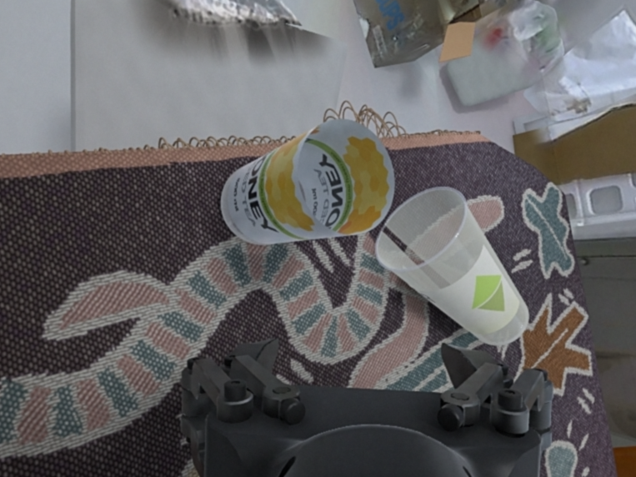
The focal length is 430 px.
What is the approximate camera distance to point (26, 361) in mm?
241

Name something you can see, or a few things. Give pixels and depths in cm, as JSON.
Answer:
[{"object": "translucent container", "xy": [481, 297], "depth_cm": 34.1}, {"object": "honey tea container", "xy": [296, 180], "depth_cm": 19.9}, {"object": "white bag", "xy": [589, 85], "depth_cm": 129.8}, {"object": "cardboard box", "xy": [423, 1], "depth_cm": 106.2}]

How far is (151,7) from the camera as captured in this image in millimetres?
559

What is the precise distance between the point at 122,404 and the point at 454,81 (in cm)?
138.6

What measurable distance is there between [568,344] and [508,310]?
0.718 ft

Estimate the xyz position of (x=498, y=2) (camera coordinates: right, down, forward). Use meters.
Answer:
(0.470, -0.613, 1.068)

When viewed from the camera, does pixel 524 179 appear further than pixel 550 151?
No

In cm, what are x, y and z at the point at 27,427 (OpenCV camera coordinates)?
(-15.6, 10.2, 24.0)

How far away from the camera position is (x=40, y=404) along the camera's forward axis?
0.243 meters

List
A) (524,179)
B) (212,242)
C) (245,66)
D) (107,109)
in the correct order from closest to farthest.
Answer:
1. (212,242)
2. (524,179)
3. (107,109)
4. (245,66)

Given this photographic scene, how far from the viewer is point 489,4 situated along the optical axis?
1.090m

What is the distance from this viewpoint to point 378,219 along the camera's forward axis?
8.82 inches

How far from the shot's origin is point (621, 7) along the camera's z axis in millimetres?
1186

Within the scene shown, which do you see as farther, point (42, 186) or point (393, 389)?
point (393, 389)

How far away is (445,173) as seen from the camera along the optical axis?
0.421m

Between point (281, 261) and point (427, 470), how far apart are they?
0.826 feet

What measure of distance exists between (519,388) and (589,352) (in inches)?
19.94

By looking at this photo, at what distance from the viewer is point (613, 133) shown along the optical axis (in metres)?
1.383
